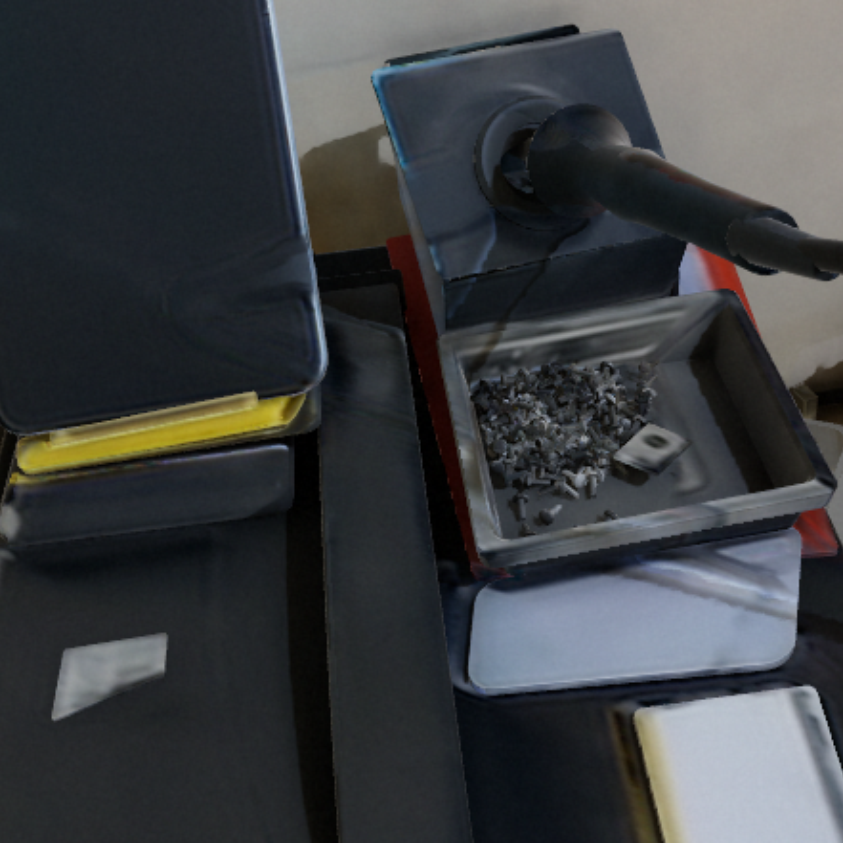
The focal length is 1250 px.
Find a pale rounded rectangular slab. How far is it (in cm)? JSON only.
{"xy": [515, 647], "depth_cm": 25.8}
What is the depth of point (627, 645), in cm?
25.6
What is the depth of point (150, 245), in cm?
29.0
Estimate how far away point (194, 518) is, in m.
0.293
